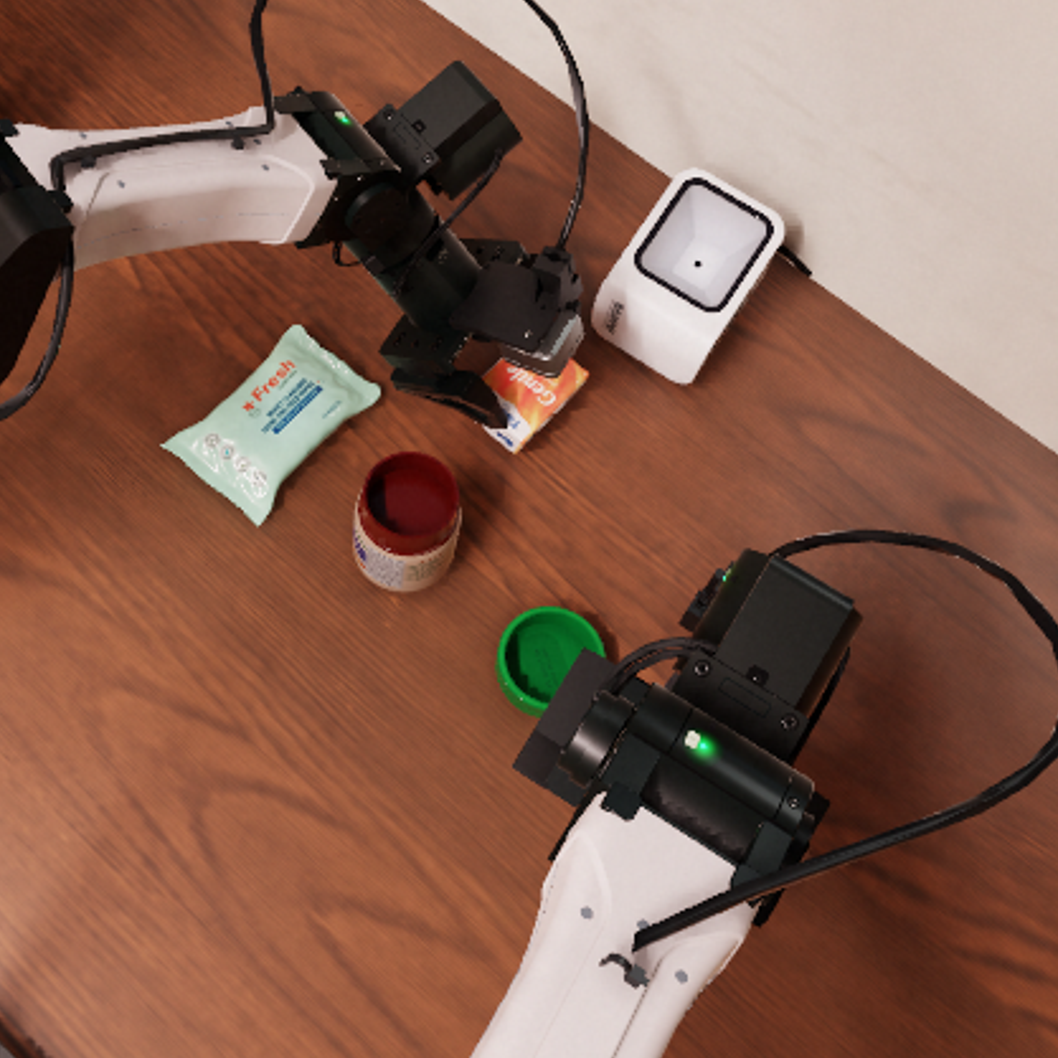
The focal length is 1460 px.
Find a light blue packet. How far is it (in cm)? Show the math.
Pixel: (308, 412)
Opposite edges: (210, 485), (332, 354)
Span in pixels = √((332 − 210)² + (485 − 354)²) = 179 px
Actual span ≈ 12.4 cm
Distance from the camera = focal length × actual span ÷ span in pixels = 1460 × 12.4 ÷ 179 = 101.1 cm
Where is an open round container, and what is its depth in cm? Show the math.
Pixel: (409, 549)
Opposite edges: (407, 451), (407, 591)
Span in pixels = 591 − 451 = 140 px
Actual span ≈ 9.3 cm
Distance from the camera = focal length × actual span ÷ span in pixels = 1460 × 9.3 ÷ 140 = 97.0 cm
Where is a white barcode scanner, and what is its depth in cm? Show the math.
Pixel: (676, 305)
Opposite edges: (633, 355), (741, 193)
Span in pixels = √((741 − 633)² + (355 − 193)²) = 195 px
Actual span ≈ 13.6 cm
Distance from the camera = focal length × actual span ÷ span in pixels = 1460 × 13.6 ÷ 195 = 101.8 cm
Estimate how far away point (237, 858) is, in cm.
85.5
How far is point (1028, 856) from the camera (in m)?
0.91
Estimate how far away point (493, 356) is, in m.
1.04
